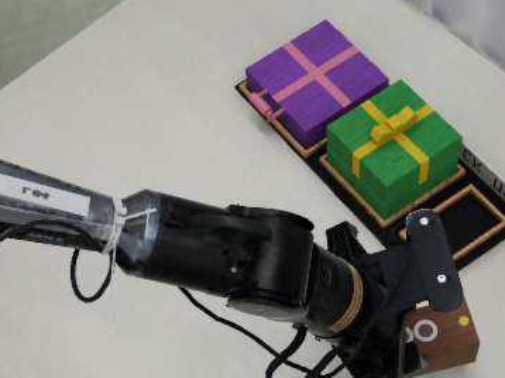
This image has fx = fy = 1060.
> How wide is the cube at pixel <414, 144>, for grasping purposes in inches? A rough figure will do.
approximately 4 in
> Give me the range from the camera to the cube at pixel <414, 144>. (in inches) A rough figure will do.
approximately 39 in
